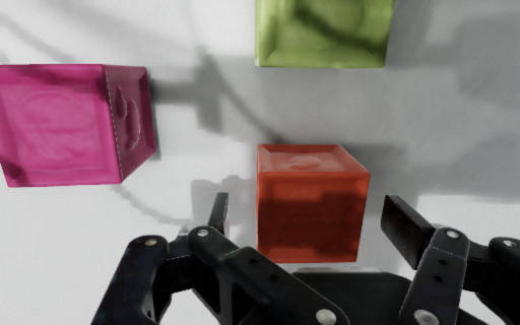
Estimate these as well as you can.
How far is the point at (26, 40) from where the fingertips are? 18.0 cm
What's the straight-line gap from fingertip to the point at (232, 37)? 10.2 cm
Lining up with the point at (13, 43) — what's the left/right and up/down move for the gripper? 16.3 cm left; 8.6 cm up
How far past the fingertips, in the pointing direction, is the point at (13, 43)? 2.5 cm
